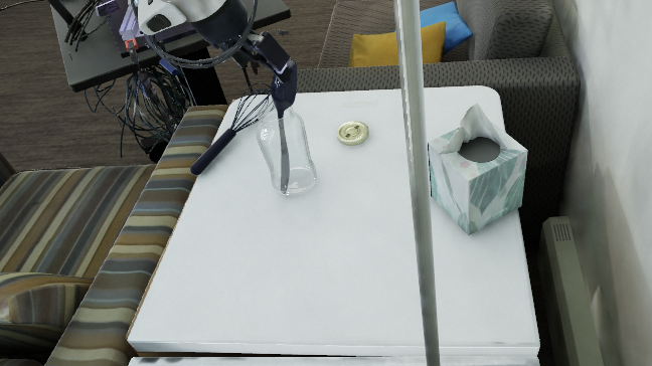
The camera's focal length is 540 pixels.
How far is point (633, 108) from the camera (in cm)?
94.7
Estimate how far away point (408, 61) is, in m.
0.32
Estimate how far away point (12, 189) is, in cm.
144.9
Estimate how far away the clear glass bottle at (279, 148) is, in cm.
90.8
